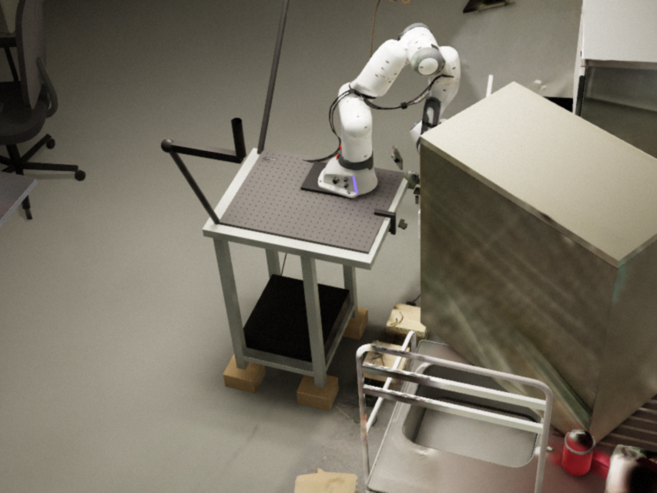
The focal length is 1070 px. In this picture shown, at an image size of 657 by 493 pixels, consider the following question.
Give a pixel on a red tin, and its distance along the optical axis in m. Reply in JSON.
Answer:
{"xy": [574, 462], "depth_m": 3.034}

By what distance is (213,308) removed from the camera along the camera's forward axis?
488.4 cm

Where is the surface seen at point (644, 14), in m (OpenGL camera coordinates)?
(1.049, 0.772, -3.574)

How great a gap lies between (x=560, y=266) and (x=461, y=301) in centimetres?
52.3

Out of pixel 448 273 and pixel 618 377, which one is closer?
pixel 618 377

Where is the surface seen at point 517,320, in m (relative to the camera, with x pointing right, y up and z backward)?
(0.542, -0.210, -3.070)

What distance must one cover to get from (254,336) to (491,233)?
1.66 m

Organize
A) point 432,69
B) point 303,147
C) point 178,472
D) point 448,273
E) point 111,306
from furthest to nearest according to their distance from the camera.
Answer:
point 303,147 → point 111,306 → point 178,472 → point 432,69 → point 448,273

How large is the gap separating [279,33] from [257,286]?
1.32 metres

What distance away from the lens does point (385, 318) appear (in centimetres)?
477.3

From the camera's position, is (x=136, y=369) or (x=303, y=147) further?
(x=303, y=147)

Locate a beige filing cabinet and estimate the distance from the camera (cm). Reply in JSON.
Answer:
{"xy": [584, 296], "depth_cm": 277.5}

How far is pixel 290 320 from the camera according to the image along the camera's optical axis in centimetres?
444.3

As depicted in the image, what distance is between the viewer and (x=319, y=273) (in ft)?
16.43

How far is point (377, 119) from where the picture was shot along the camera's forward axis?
5.88 metres

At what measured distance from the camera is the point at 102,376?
15.167 ft

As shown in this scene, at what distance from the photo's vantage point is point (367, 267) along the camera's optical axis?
12.396 feet

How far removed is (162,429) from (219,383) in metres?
0.32

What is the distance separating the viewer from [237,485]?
4.17 m
